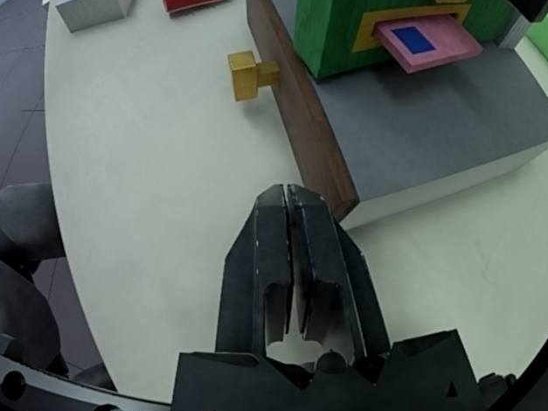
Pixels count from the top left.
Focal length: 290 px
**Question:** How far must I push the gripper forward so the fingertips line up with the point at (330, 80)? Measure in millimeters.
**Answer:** Approx. 22 mm.

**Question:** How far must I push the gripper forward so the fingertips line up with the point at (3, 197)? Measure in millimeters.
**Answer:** Approx. 99 mm.

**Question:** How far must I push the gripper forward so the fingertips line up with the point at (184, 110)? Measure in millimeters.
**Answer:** Approx. 69 mm.

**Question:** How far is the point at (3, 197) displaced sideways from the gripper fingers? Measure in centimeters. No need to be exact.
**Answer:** Roughly 30 cm to the left for the point at (3, 197).

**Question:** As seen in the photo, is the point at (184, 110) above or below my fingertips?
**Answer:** The point at (184, 110) appears above the fingertips in the photo.

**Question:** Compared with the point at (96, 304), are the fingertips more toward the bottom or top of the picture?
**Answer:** The fingertips are closer to the top edge than the point at (96, 304).

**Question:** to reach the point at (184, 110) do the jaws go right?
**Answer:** No.

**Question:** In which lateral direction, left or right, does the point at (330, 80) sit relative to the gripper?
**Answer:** My answer: right.

